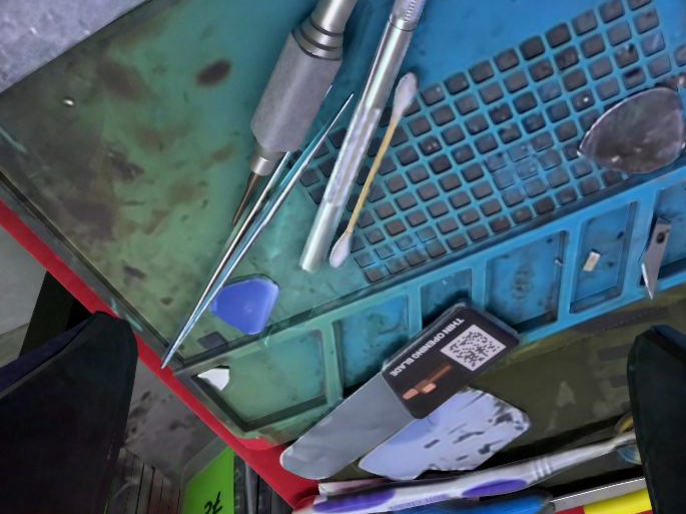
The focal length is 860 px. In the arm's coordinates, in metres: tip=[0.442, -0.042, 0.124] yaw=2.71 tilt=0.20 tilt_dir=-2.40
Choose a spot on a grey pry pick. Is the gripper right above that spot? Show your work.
Grey pry pick: pixel (651, 126)
Going straight down, the gripper lands at: (347, 13)
Gap right in the picture ≈ 0.093 m
Gap up in the picture ≈ -0.045 m
Picture right, in the arm's axes = (cos(yaw), sin(yaw)) = (cos(2.71), sin(2.71)) = (-0.908, 0.418)
Picture up, in the arm's axes = (-sin(yaw), cos(yaw)) = (-0.418, -0.908)
Move = gap right · picture right + gap up · picture up = 0.093 · (-0.908, 0.418) + (-0.045) · (-0.418, -0.908) = (-0.066, 0.080) m
Goal = tip + move = (0.442, -0.042) + (-0.066, 0.080) = (0.376, 0.038) m
Distance to move = √((-0.066)² + 0.080²) = 0.104 m
Lined up (within 0.02 m)? 0.104 ≥ 0.02, so no
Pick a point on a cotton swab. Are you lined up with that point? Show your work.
Cotton swab: pixel (403, 95)
Going straight down, the gripper lands at: (347, 13)
Gap right in the picture ≈ 0.016 m
Gap up in the picture ≈ -0.028 m
Picture right, in the arm's axes = (cos(yaw), sin(yaw)) = (cos(2.71), sin(2.71)) = (-0.908, 0.418)
Picture up, in the arm's axes = (-sin(yaw), cos(yaw)) = (-0.418, -0.908)
Move = gap right · picture right + gap up · picture up = 0.016 · (-0.908, 0.418) + (-0.028) · (-0.418, -0.908) = (-0.003, 0.032) m
Goal = tip + move = (0.442, -0.042) + (-0.003, 0.032) = (0.439, -0.010) m
Distance to move = √((-0.003)² + 0.032²) = 0.032 m
Lined up (within 0.02 m)? 0.032 ≥ 0.02, so no
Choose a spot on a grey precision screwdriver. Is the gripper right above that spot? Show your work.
Grey precision screwdriver: pixel (276, 123)
Going straight down, the gripper lands at: (347, 13)
Gap right in the picture ≈ -0.021 m
Gap up in the picture ≈ -0.031 m
Picture right, in the arm's axes = (cos(yaw), sin(yaw)) = (cos(2.71), sin(2.71)) = (-0.908, 0.418)
Picture up, in the arm's axes = (-sin(yaw), cos(yaw)) = (-0.418, -0.908)
Move = gap right · picture right + gap up · picture up = -0.021 · (-0.908, 0.418) + (-0.031) · (-0.418, -0.908) = (0.032, 0.019) m
Goal = tip + move = (0.442, -0.042) + (0.032, 0.019) = (0.474, -0.023) m
Distance to move = √(0.032² + 0.019²) = 0.037 m
Lined up (within 0.02 m)? 0.037 ≥ 0.02, so no
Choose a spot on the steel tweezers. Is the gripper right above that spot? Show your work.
Steel tweezers: pixel (220, 271)
Going straight down, the gripper lands at: (347, 13)
Gap right in the picture ≈ -0.043 m
Gap up in the picture ≈ -0.090 m
Picture right, in the arm's axes = (cos(yaw), sin(yaw)) = (cos(2.71), sin(2.71)) = (-0.908, 0.418)
Picture up, in the arm's axes = (-sin(yaw), cos(yaw)) = (-0.418, -0.908)
Move = gap right · picture right + gap up · picture up = -0.043 · (-0.908, 0.418) + (-0.090) · (-0.418, -0.908) = (0.077, 0.064) m
Goal = tip + move = (0.442, -0.042) + (0.077, 0.064) = (0.519, 0.022) m
Distance to move = √(0.077² + 0.064²) = 0.100 m
Lined up (within 0.02 m)? 0.100 ≥ 0.02, so no
